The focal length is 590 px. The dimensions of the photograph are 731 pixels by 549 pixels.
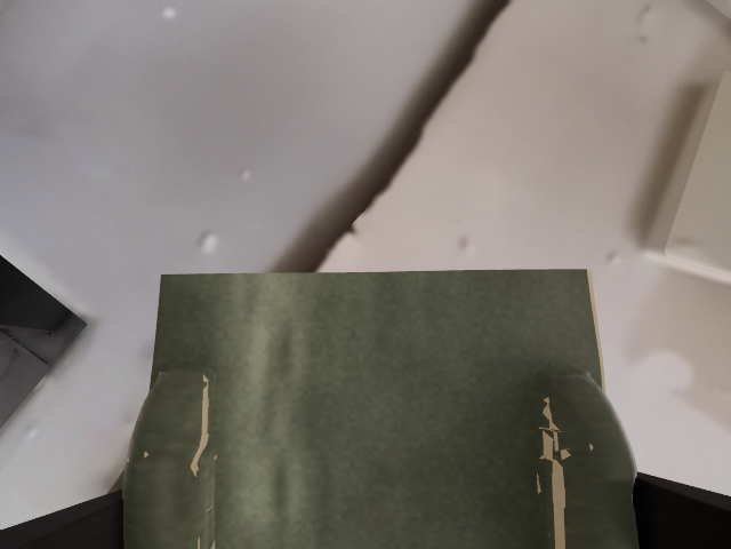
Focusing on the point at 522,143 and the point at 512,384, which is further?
the point at 522,143

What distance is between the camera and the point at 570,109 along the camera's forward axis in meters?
0.162

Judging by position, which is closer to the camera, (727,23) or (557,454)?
(557,454)

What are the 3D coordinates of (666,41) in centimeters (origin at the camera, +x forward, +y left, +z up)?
(16.6, -8.4, 6.5)

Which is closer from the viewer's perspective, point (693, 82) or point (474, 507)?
point (474, 507)

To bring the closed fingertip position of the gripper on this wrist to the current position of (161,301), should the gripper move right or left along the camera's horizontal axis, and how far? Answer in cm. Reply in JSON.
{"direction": "left", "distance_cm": 3.4}

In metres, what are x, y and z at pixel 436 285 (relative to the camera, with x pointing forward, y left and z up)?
(0.093, -0.011, -0.002)

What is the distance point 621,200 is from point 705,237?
22 mm

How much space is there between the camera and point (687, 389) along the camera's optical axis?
0.151 meters

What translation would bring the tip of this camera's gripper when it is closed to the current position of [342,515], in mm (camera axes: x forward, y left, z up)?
(-1, 5, 1)

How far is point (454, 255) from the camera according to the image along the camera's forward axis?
6.11 inches

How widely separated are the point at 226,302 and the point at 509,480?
5.0cm

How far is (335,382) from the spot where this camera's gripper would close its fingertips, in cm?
2.1

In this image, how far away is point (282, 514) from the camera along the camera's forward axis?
0.286ft

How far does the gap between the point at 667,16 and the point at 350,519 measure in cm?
16.1

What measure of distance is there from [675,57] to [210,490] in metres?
0.163

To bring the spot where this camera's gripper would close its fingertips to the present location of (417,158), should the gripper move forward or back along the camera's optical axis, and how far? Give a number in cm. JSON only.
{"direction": "forward", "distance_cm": 7.0}

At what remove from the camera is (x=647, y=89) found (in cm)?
16.4

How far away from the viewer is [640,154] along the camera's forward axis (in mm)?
161

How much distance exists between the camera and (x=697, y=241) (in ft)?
0.479

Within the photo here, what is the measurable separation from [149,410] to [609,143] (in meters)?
0.136

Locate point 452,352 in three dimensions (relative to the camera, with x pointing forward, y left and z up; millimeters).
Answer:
(91, -13, -12)

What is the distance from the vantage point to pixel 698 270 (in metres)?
0.156

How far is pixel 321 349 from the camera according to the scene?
3.59 inches

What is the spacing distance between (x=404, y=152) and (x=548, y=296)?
0.078m
